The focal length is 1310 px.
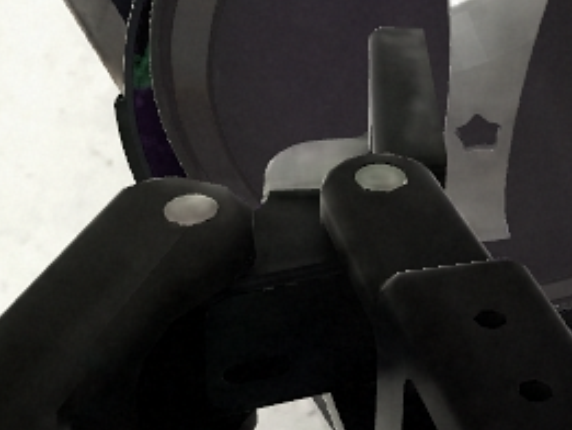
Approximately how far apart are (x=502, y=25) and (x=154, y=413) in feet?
0.315

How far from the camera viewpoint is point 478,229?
9.09 inches

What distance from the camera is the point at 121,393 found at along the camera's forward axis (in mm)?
107

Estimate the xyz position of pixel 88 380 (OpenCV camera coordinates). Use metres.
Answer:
(-0.015, 0.013, 0.102)

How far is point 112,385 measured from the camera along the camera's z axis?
105mm

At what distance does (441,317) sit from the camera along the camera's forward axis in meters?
0.100

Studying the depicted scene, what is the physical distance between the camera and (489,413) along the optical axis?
0.091 meters

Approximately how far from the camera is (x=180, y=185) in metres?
0.126

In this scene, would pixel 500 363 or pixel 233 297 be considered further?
pixel 233 297

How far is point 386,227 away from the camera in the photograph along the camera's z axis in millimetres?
119

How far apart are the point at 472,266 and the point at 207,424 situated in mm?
37

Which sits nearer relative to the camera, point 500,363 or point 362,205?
point 500,363

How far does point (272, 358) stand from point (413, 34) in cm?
5.4

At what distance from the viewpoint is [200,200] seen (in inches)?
4.85

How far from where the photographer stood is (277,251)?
126 millimetres

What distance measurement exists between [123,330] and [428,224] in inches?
1.18

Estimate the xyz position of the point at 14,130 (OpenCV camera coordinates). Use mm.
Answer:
(-68, -21, 331)

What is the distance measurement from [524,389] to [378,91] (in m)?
0.063

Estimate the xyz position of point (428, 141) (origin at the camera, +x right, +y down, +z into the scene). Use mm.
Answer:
(15, -8, 139)
